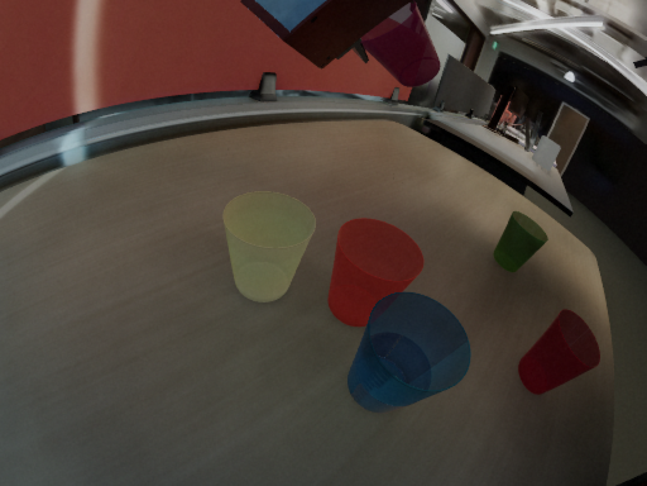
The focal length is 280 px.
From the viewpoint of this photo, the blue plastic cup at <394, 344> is 21.3 centimeters away.
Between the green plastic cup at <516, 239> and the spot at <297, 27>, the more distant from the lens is the green plastic cup at <516, 239>.
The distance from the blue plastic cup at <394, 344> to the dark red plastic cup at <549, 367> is 18.0 centimeters.
